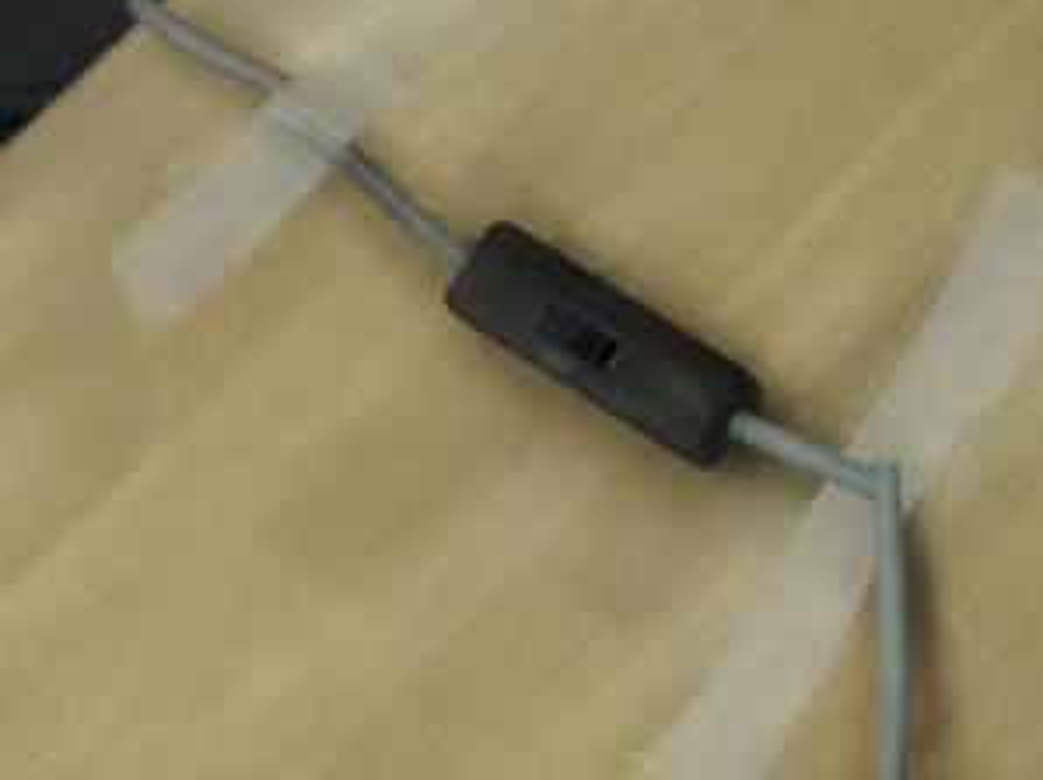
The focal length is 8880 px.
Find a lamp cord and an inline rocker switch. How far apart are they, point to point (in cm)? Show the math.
Lamp cord: at (845, 470), depth: about 161.9 cm
Inline rocker switch: at (519, 316), depth: about 163.3 cm
Gap in the image plane: about 6.7 cm
Depth gap = 163.3 - 161.9 = 1.4 cm
Straight-line distance = sqrt(gap in the image plane^2 + depth gap^2) = sqrt(6.7^2 + 1.4^2) = 6.8 cm
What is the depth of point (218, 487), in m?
1.656
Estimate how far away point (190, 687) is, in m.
1.646
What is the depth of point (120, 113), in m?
1.682
